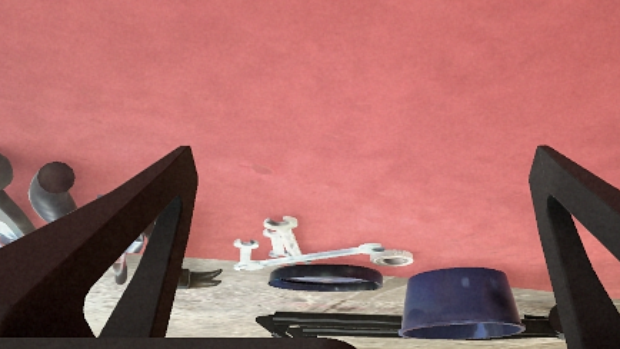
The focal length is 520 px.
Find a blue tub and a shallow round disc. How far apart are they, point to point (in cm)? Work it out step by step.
Blue tub: at (475, 296), depth ≈ 55.6 cm
Shallow round disc: at (349, 272), depth ≈ 53.9 cm
Offset across the image ≈ 13.8 cm
Depth offset = 55.6 - 53.9 = 1.7 cm
Distance = √(offset across the image² + depth offset²) = √(13.8² + 1.7²) = 13.9 cm
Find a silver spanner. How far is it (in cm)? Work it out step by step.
Location: (250, 266)
Edges: (238, 266), (384, 246)
Size in the image = √((384 - 238)² + (266 - 246)²) = 147 px
Actual size ≈ 14.8 cm
Depth = focal length × actual size / size in the image = 520 × 14.8 / 147 = 52.4 cm
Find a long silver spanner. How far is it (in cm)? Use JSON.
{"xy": [282, 229], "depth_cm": 44.3}
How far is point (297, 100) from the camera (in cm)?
27.5
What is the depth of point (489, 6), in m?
0.212
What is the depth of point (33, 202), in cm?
34.5
